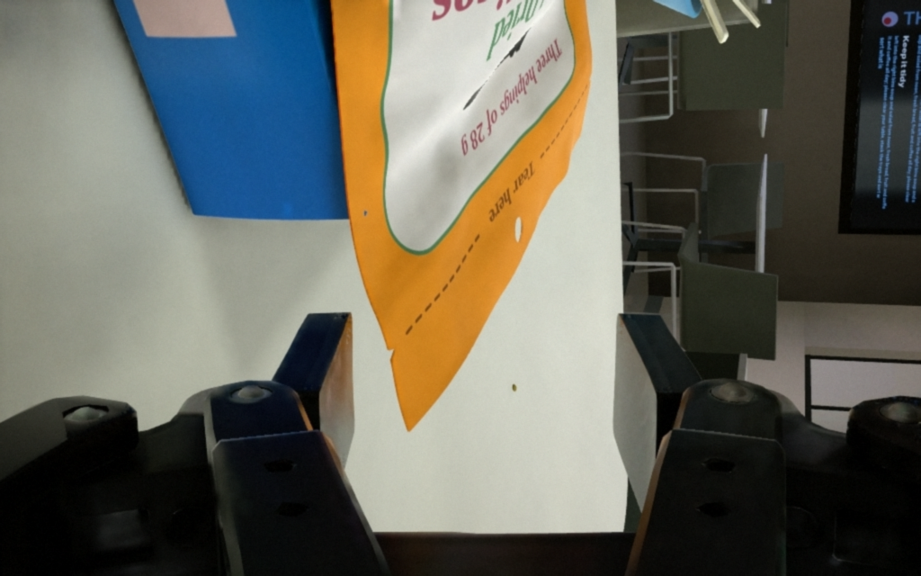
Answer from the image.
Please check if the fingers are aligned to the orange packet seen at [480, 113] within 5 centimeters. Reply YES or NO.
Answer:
YES
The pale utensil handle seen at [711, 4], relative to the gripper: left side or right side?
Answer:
right
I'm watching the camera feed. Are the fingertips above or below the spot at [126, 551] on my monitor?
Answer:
above
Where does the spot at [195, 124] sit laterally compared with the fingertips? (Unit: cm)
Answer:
5.4 centimeters left
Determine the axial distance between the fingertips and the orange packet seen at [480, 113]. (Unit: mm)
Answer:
around 86 millimeters
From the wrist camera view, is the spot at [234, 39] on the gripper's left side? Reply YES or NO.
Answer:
YES
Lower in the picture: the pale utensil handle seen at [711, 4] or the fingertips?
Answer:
the fingertips
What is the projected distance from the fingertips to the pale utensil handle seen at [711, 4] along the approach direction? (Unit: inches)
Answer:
around 11.6 inches
